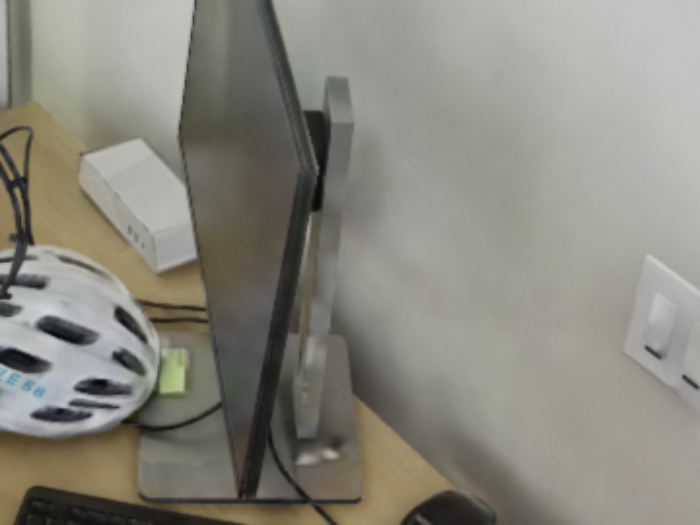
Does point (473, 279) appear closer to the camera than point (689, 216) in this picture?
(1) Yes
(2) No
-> 2
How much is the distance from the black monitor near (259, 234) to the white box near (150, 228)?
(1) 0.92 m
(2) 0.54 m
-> 2
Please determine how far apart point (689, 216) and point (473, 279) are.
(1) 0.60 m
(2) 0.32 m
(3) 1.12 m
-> 2
